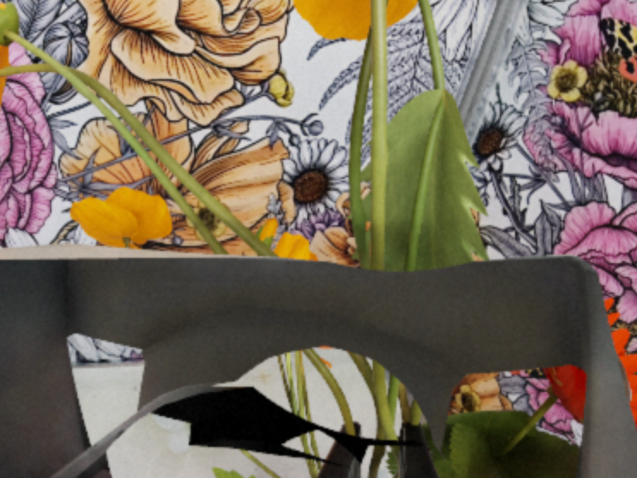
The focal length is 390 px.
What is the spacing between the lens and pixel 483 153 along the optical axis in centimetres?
53.6

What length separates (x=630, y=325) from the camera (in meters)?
0.35

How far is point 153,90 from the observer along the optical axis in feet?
1.24

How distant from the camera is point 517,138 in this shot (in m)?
0.48

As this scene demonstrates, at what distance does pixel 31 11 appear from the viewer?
0.903 ft

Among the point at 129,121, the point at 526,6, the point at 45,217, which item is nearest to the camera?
the point at 129,121

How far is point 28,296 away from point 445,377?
2.3 centimetres

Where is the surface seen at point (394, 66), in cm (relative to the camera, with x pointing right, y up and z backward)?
(9.4, 22.5, -47.2)

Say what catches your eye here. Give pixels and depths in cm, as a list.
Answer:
- orange poppy spray [412,164]: 7.4 cm

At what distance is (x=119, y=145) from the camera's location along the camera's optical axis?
0.40 metres

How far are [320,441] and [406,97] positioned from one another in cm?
50.4

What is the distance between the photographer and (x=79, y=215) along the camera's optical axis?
0.20 metres

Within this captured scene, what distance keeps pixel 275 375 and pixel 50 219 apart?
40.0 cm

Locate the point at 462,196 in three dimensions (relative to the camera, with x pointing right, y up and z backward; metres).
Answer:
(0.025, 0.007, -0.065)

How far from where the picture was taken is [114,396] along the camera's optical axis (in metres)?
0.49

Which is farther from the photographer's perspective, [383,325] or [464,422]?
[464,422]

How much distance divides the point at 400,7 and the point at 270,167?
1.350ft

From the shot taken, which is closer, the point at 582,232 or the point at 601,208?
the point at 601,208
